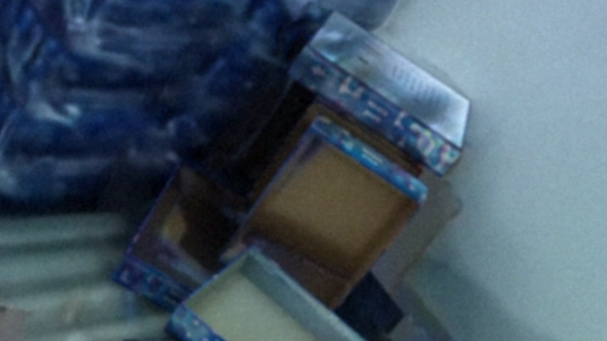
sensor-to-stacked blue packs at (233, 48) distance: 855 millimetres
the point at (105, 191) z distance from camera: 878 millimetres
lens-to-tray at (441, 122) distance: 800 millimetres
